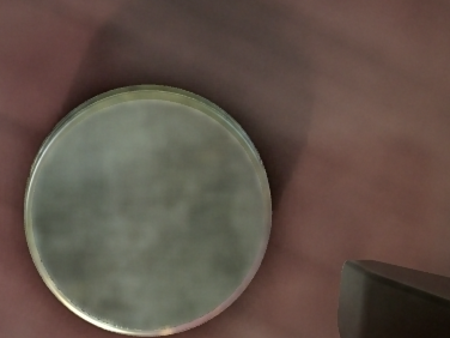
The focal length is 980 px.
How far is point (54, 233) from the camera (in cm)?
17.0
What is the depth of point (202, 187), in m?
0.169
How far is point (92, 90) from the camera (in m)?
0.175
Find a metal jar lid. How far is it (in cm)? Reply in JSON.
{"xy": [186, 177], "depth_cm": 16.8}
